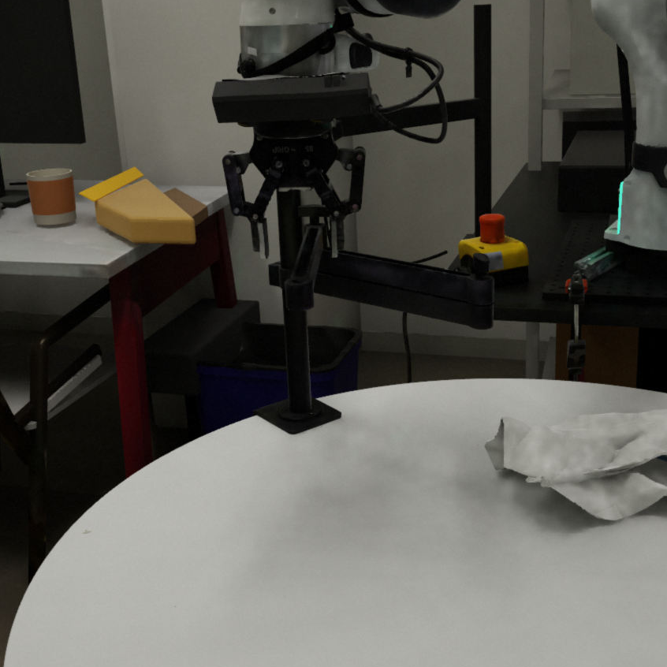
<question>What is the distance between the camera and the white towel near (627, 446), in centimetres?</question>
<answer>100</answer>
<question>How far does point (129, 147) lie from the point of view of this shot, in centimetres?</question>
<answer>258</answer>
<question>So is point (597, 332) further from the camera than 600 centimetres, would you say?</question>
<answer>No</answer>
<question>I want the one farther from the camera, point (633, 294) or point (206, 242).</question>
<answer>point (206, 242)</answer>
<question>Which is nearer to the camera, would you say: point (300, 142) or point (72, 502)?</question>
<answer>point (300, 142)</answer>
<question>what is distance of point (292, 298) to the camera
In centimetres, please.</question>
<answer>90</answer>
